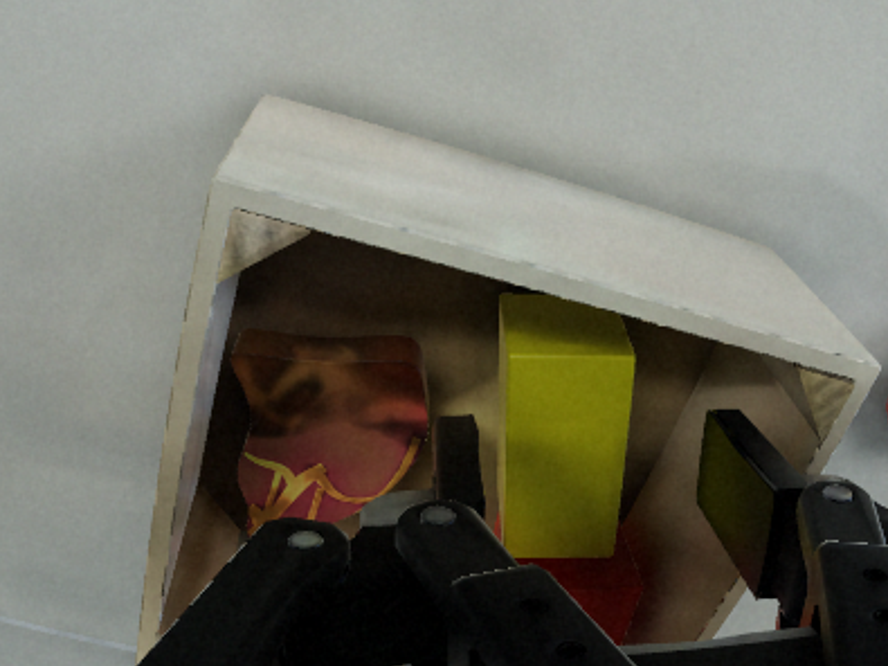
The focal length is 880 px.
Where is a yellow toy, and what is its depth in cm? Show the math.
Position in the image: (576, 347)
Edge pixels: (499, 425), (629, 427)
Apparent span = √((629 − 499)² + (427 − 425)²) = 130 px
Physical span ≈ 3.0 cm
Depth = focal length × physical span / apparent span = 880 × 3.0 / 130 = 20.3 cm
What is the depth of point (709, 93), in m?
0.199
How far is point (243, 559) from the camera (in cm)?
10.7
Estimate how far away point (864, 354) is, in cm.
16.4
